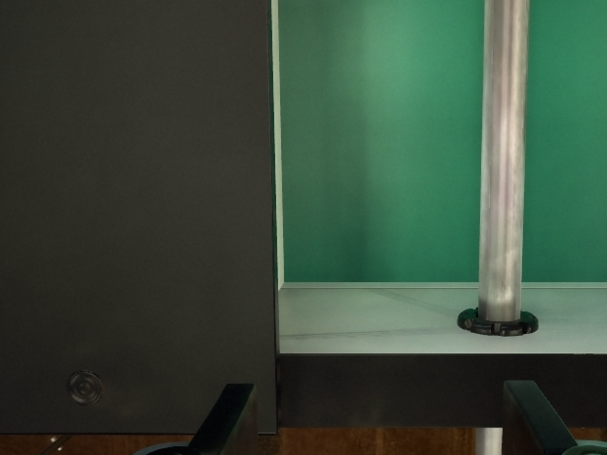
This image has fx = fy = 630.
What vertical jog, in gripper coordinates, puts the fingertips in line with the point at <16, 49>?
96 millimeters up.
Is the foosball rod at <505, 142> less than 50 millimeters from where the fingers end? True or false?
False.
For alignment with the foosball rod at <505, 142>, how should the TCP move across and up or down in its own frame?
45 millimeters to the right; 69 millimeters up.
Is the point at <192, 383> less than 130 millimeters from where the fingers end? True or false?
True.
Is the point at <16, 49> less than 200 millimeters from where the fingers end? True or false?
True.
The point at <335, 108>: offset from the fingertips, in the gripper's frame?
21 millimeters to the left; 85 millimeters up; 158 millimeters forward.
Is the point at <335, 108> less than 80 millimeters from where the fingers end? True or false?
False.
